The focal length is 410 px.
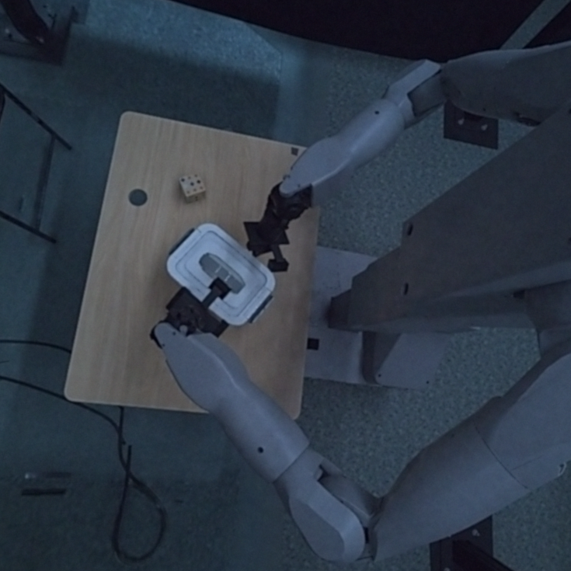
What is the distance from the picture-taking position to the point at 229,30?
196.0cm

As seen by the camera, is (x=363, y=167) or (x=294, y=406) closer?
(x=294, y=406)

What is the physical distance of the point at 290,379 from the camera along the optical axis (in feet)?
3.68

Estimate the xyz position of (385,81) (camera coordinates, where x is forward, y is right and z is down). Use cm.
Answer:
(207.4, 50.4, -102.2)

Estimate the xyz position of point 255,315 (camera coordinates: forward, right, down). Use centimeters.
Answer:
(103.6, -7.6, 7.5)

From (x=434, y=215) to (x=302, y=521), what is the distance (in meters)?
0.55

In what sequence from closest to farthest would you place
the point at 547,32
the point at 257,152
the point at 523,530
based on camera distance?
the point at 257,152
the point at 547,32
the point at 523,530

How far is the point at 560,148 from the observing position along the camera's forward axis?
45.9 centimetres

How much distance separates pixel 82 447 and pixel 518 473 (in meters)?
1.50

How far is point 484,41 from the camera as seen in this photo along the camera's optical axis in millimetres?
1835

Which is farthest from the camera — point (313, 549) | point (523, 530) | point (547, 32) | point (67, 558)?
point (523, 530)

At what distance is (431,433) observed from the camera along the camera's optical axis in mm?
1786

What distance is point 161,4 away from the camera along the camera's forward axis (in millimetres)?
1919

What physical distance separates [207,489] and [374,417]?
738mm

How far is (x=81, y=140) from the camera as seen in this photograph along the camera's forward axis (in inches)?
68.25

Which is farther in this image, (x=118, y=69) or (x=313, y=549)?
(x=118, y=69)

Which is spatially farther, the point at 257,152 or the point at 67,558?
the point at 67,558

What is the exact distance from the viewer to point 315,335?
4.997ft

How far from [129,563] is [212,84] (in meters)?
1.98

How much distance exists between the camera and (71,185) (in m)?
1.69

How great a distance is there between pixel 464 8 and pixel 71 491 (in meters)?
2.40

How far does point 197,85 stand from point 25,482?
1749 mm

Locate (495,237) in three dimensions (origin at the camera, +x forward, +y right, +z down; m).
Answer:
(0.544, 0.278, -0.064)
